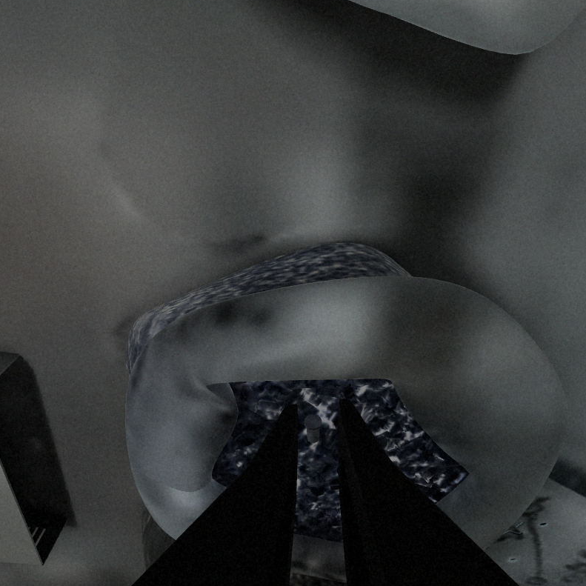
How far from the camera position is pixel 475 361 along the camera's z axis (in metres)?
0.093

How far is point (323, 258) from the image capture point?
13.2cm

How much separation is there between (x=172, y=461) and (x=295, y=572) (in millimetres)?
81

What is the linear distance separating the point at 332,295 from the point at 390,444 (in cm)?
6.4

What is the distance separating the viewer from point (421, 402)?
0.327ft

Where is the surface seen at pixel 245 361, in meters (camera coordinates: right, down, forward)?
(-0.011, 0.016, 0.092)

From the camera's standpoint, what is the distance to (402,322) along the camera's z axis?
0.293ft

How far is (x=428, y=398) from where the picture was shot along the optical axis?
0.323 ft

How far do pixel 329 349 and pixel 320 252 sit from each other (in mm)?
54

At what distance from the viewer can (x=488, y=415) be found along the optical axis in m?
0.102

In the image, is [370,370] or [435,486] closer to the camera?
[370,370]

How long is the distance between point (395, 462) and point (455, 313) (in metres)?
0.067

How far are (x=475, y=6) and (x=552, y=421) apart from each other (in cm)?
10.5

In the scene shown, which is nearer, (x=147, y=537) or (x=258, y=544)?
(x=258, y=544)

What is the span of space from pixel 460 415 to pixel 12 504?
0.708 feet

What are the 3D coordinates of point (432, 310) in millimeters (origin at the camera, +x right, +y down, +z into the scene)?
(33, 4, 90)

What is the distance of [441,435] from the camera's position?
108 millimetres

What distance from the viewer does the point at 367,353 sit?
9.0cm

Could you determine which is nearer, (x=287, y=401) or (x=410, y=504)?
(x=410, y=504)

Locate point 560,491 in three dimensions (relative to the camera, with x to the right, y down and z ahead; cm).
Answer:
(12.6, 9.4, 17.5)

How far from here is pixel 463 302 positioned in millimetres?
92

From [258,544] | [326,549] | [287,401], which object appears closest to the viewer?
[258,544]

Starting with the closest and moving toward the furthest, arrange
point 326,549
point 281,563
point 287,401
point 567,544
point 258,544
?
point 258,544 → point 281,563 → point 287,401 → point 326,549 → point 567,544
